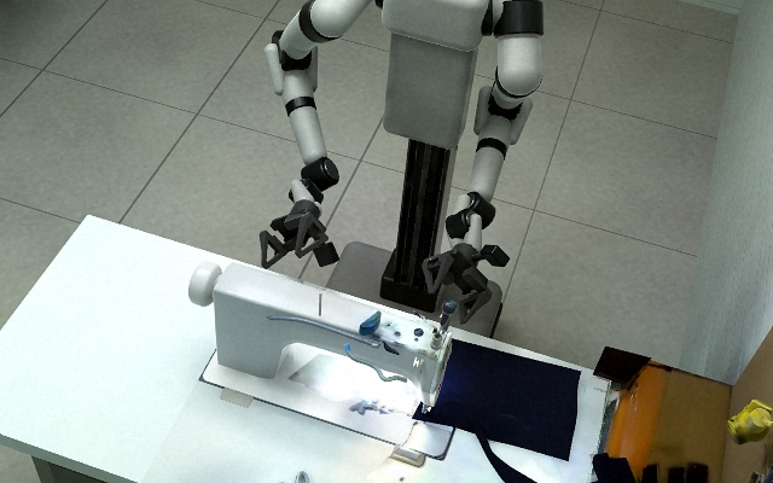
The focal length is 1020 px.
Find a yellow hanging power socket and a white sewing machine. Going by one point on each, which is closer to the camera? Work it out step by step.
Yellow hanging power socket: pixel (747, 428), depth ≈ 159.1 cm
White sewing machine: pixel (249, 341), depth ≈ 185.8 cm
Comparison: 159.1 < 185.8
Answer: yellow hanging power socket
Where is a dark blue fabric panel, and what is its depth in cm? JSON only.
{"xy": [500, 384], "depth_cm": 195.6}
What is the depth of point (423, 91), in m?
2.085
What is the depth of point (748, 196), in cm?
263.5
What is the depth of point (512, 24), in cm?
189.7
